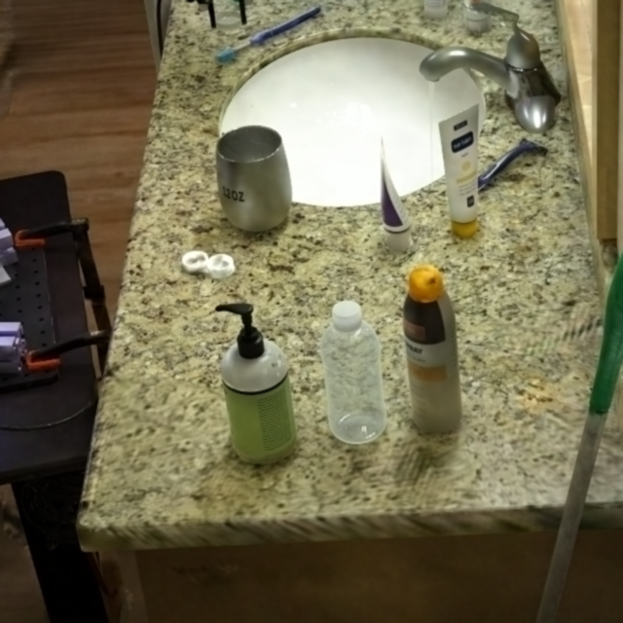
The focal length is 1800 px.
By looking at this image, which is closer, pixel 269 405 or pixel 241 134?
pixel 269 405

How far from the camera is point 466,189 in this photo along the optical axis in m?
2.074

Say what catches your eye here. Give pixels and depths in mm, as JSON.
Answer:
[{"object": "spray bottle", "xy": [437, 405], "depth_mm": 1832}, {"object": "tap", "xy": [520, 91], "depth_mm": 2294}, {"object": "green handled pole", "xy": [586, 447], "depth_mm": 1687}, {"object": "grey metal cup", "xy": [250, 201], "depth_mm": 2112}, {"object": "green soap bottle", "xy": [257, 378], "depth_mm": 1773}, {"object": "clear plastic bottle", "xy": [364, 399], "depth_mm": 1814}]

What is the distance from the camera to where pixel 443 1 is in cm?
249.5

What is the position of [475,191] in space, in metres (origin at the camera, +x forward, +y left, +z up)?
(2.085, -0.190, 0.139)

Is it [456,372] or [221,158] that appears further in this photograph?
[221,158]

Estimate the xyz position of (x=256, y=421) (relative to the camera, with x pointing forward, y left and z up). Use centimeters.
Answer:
(180.4, 5.5, -11.1)

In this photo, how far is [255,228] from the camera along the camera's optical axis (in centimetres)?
214.2

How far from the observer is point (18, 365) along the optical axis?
2163 millimetres

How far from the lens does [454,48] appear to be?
2.289 meters

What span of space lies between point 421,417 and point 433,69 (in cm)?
60.7

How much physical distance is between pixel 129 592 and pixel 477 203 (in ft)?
1.997

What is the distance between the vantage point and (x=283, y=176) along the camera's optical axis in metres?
2.118

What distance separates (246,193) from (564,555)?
0.598 meters

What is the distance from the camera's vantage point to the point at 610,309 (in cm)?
158.8

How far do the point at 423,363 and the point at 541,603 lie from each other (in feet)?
0.899

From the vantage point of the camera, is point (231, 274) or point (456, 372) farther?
point (231, 274)

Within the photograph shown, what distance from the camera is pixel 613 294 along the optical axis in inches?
62.15
